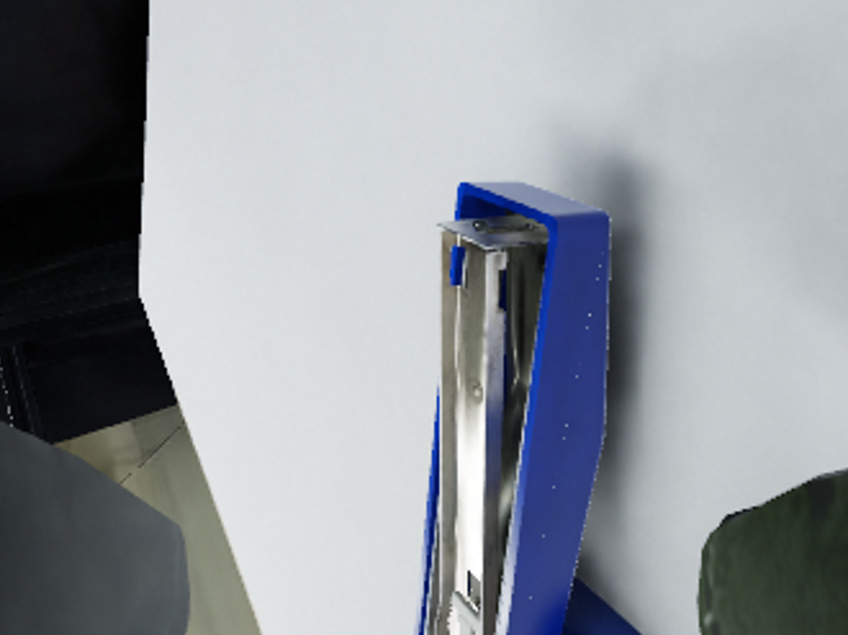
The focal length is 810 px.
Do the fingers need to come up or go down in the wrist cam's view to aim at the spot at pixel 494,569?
Down.
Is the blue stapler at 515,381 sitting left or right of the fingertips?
Right.
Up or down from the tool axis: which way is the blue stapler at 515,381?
Down.
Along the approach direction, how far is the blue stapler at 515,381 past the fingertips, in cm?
About 6.4 cm.
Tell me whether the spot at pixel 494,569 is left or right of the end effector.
Right.
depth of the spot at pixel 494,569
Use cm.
About 13.3 cm.
